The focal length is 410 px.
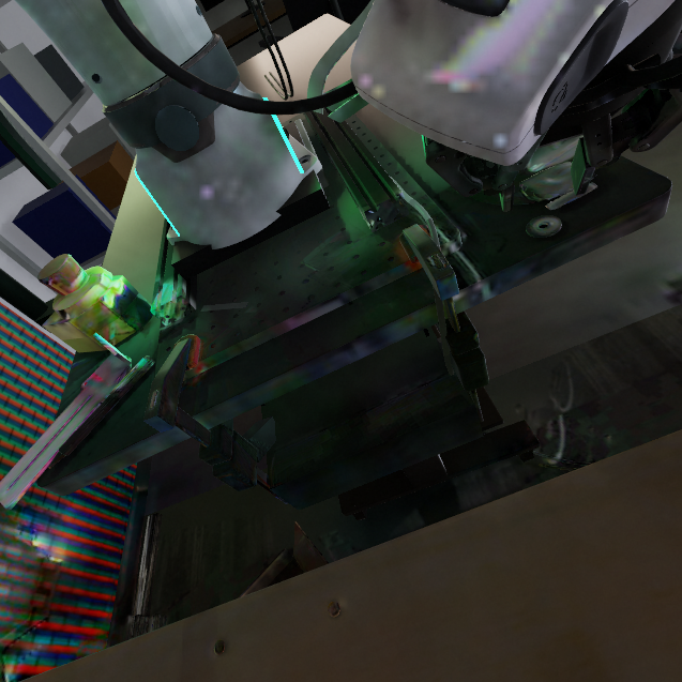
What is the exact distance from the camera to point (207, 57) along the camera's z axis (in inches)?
12.31

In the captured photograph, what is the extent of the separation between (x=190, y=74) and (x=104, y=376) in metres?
0.36

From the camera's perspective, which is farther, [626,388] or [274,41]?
[626,388]

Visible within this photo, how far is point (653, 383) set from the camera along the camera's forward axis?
1.09 m

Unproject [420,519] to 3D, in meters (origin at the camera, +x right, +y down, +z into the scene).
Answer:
(0.206, 0.473, 1.086)

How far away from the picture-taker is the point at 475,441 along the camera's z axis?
3.430 feet

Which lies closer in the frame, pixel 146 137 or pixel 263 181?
pixel 146 137

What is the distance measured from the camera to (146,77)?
0.981 feet

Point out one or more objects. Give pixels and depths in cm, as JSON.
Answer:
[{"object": "yellow container", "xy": [124, 307], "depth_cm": 44.5}]

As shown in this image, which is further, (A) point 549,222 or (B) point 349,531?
(B) point 349,531

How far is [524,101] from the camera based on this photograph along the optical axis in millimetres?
109

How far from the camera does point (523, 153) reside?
125 mm

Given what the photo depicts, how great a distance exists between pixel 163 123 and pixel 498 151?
29.7cm

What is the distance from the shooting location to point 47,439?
0.39 m

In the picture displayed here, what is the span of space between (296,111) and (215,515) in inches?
54.63

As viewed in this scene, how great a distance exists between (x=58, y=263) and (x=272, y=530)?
1.03 metres

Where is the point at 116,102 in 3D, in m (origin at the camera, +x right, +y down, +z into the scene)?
(-0.178, -0.189, 0.314)

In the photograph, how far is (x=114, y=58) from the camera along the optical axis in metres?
0.29
